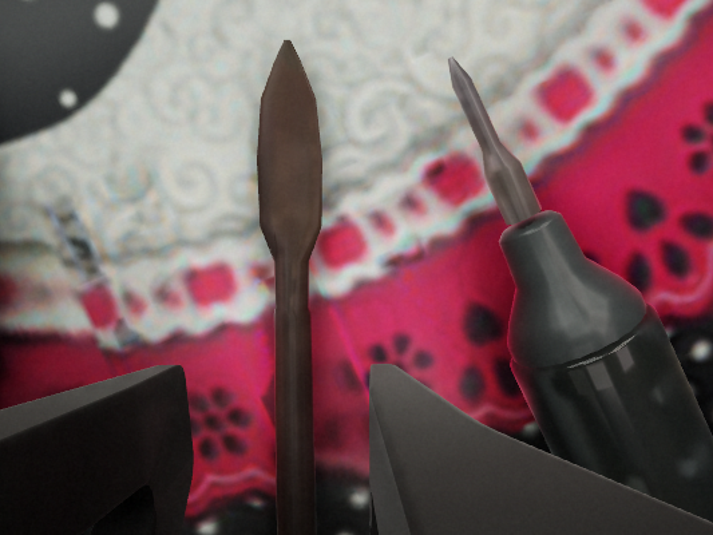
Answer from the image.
> distance from the spot at pixel x=410, y=455 to the spot at pixel x=127, y=55 (inches)?
2.6 in
> Let me know whether the spot at pixel x=410, y=455 is farther from the camera than 2.3 in.
nope
> How far is the spot at pixel x=127, y=55 from me, looking through this camera (inches)?
3.4 in
> how far is it the spot at pixel x=185, y=474 to the spot at pixel x=542, y=222
In inches, please.
1.9 in
